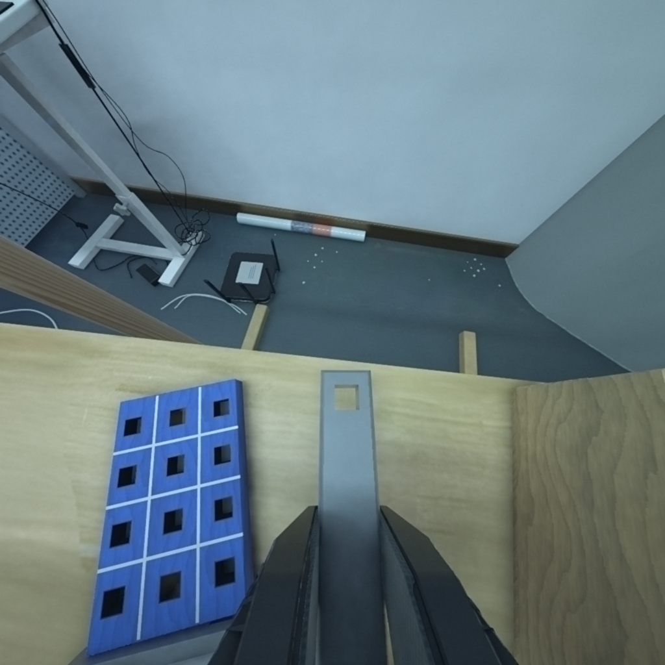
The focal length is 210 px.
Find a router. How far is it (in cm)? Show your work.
Pixel: (260, 277)
Edges: (214, 291), (279, 267)
Size in pixels = √((279 − 214)² + (291 − 267)²) = 69 px
Actual size ≈ 28.0 cm
Distance from the camera = focal length × actual size ÷ size in pixels = 210 × 28.0 ÷ 69 = 85.2 cm
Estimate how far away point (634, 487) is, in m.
0.068
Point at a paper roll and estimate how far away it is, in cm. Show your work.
Pixel: (253, 221)
Edges: (237, 217), (364, 236)
Size in pixels = √((364 − 237)² + (236 − 217)²) = 128 px
Actual size ≈ 60.5 cm
Distance from the camera = focal length × actual size ÷ size in pixels = 210 × 60.5 ÷ 128 = 99.3 cm
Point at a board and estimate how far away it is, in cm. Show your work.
Pixel: (150, 507)
Edges: (106, 510), (250, 529)
Size in pixels = √((250 − 106)² + (529 − 510)²) = 145 px
Actual size ≈ 6.5 cm
Distance from the camera = focal length × actual size ÷ size in pixels = 210 × 6.5 ÷ 145 = 9.4 cm
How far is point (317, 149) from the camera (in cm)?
72.9
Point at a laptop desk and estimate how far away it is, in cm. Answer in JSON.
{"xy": [28, 15], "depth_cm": 41.3}
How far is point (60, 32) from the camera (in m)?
0.586
